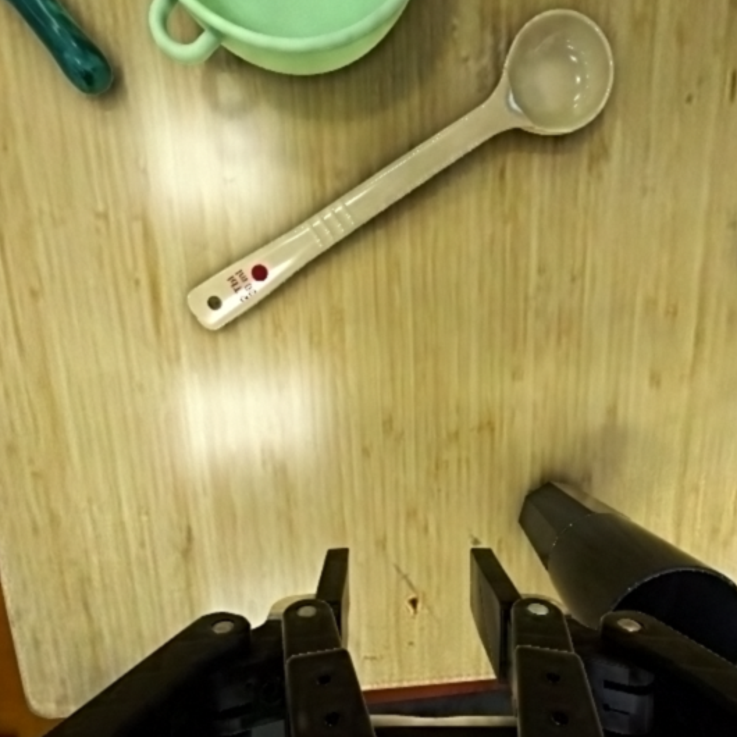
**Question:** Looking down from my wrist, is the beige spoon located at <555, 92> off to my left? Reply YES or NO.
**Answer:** NO

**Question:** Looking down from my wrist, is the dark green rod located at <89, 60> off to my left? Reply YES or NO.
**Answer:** YES

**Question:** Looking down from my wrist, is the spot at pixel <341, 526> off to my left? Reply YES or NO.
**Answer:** YES

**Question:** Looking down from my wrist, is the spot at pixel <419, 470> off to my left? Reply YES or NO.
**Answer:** NO

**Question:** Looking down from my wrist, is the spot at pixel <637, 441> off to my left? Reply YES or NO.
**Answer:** NO

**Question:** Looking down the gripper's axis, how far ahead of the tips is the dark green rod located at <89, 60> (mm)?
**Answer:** approximately 103 millimetres

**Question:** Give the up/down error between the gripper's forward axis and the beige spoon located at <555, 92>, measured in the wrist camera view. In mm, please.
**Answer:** up 241 millimetres

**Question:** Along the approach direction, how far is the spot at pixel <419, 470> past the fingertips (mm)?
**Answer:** approximately 173 millimetres

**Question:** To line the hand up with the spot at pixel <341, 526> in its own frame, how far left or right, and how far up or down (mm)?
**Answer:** left 38 millimetres, down 50 millimetres

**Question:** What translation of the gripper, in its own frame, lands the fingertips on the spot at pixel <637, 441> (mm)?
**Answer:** right 183 millimetres, up 12 millimetres, forward 182 millimetres

